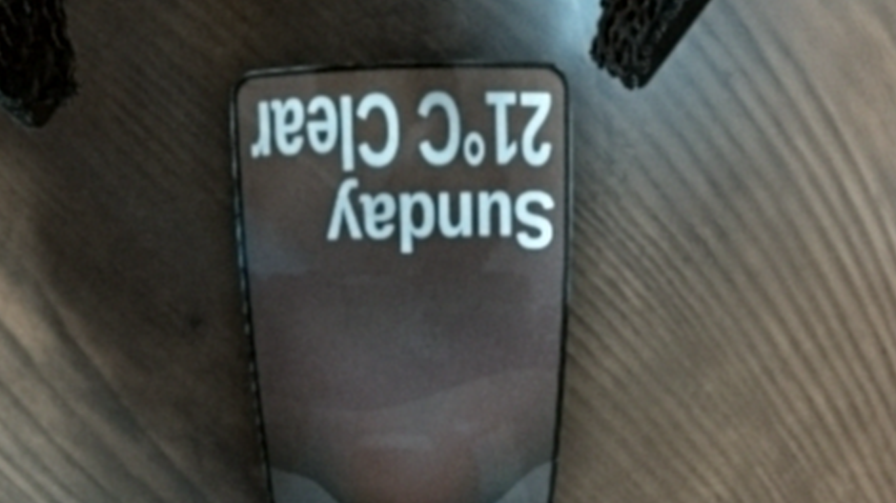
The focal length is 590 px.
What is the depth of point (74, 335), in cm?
15.2
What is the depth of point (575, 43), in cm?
12.7
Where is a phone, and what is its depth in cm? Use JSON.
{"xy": [465, 175], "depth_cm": 12.8}
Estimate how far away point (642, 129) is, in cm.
13.2
